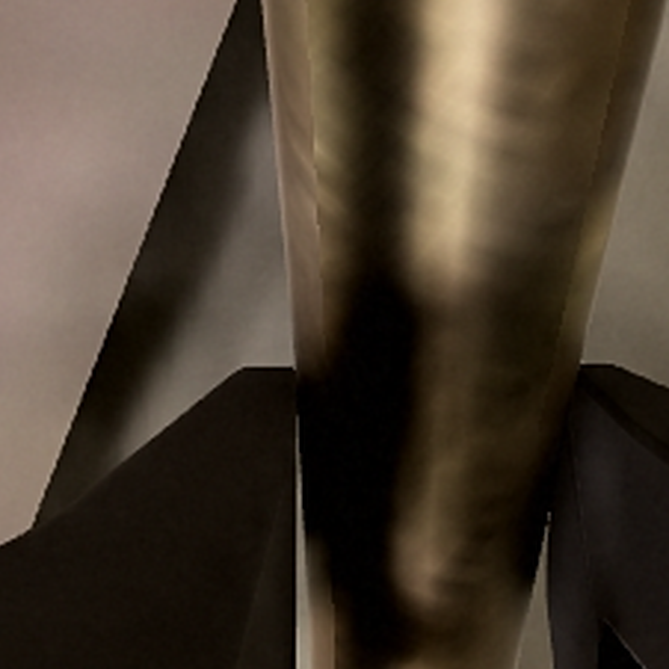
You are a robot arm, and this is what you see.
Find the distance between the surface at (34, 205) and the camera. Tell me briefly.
About 11.9 centimetres.
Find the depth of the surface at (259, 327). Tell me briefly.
Depth: 15.3 centimetres.
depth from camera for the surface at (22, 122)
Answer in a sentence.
The depth is 11.4 centimetres.
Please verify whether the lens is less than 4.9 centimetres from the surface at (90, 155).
No.
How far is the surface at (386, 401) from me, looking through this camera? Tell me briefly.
7.9 centimetres.
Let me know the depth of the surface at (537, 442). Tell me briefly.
About 8.3 centimetres from the camera.
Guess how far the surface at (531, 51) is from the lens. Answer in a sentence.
I'd estimate 6.4 centimetres.
